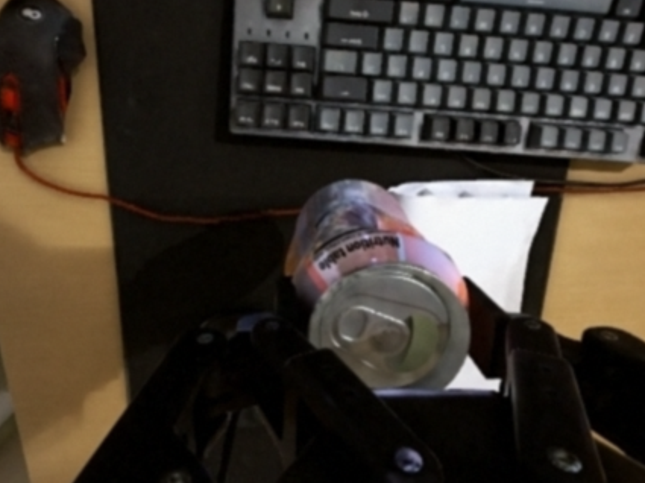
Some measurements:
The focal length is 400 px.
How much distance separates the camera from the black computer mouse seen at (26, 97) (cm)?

28.2 cm

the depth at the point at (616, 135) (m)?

0.322 m

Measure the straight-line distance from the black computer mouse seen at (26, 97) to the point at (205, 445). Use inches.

12.1 in

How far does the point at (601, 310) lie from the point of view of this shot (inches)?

16.5 in

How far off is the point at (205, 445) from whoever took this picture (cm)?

10.6 cm

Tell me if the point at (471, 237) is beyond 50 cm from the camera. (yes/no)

No

